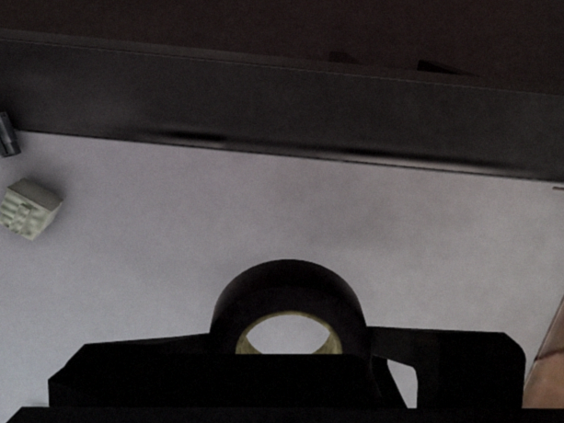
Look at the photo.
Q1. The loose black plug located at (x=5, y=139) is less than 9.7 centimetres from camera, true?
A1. No.

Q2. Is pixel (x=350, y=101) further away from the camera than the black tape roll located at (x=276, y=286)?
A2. Yes.

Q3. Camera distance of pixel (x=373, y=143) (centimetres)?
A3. 20.2 centimetres or so.

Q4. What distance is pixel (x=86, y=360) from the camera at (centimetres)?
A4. Roughly 10.2 centimetres from the viewpoint.

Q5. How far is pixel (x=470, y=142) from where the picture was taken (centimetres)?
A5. That's 20.2 centimetres.

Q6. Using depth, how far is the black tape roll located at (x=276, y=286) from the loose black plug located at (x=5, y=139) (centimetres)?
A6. Roughly 13.3 centimetres in a straight line.

